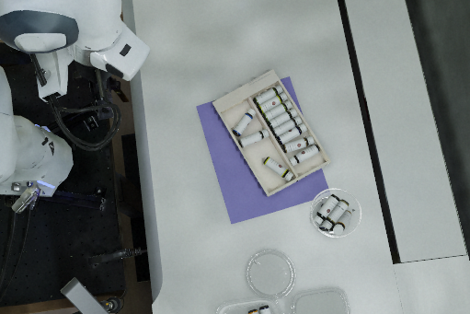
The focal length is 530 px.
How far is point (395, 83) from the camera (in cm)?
137.1
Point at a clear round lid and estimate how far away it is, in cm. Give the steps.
Position in the image: (258, 273)
Opposite edges: (244, 274), (296, 274)
Apparent size = 296 - 244 = 52 px
True size: about 12.3 cm
Depth = focal length * true size / apparent size = 530 * 12.3 / 52 = 125.4 cm
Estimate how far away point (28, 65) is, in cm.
149.0
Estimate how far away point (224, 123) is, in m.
1.375
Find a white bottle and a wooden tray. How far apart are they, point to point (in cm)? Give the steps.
White bottle: pixel (283, 116), depth: about 136.2 cm
Wooden tray: pixel (244, 98), depth: about 138.3 cm
Difference in the image plane: about 11.0 cm
Depth difference = 138.3 - 136.2 = 2.1 cm
Distance = sqrt(difference in the image plane^2 + depth difference^2) = sqrt(11.0^2 + 2.1^2) = 11.2 cm
